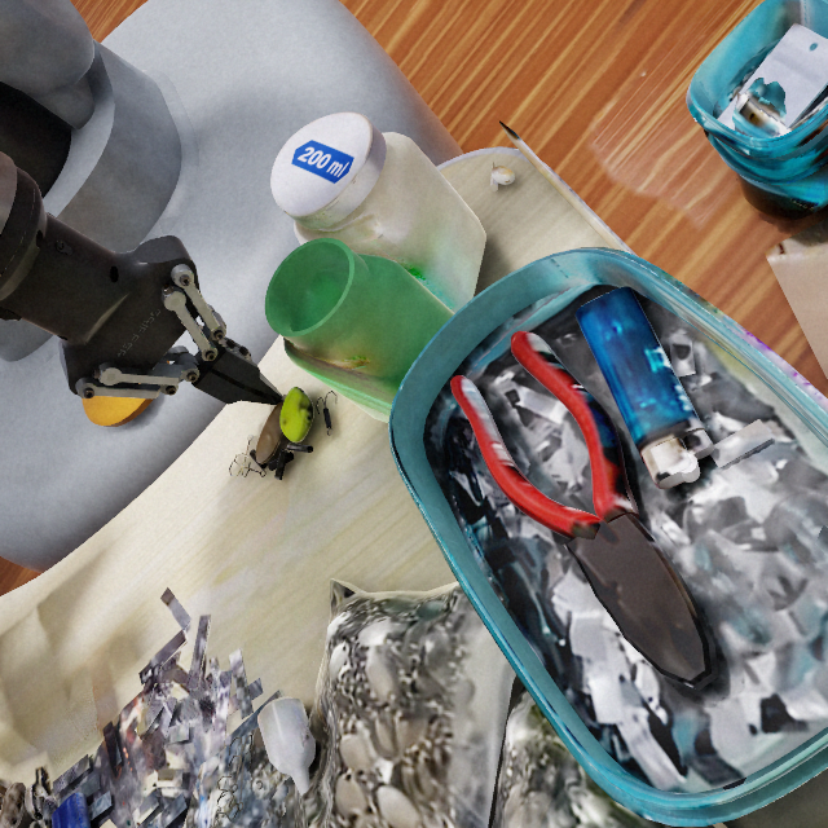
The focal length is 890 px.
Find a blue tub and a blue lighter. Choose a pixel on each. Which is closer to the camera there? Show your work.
Blue tub: at (780, 17), depth ≈ 64.7 cm
Blue lighter: at (661, 434), depth ≈ 32.0 cm
Depths: 32.0 < 64.7
Closer: blue lighter
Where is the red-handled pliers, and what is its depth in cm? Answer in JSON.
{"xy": [690, 659], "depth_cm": 28.4}
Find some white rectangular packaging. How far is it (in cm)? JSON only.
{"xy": [800, 79], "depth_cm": 62.3}
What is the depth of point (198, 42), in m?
0.774
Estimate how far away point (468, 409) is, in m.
0.368
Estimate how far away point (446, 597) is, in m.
0.395
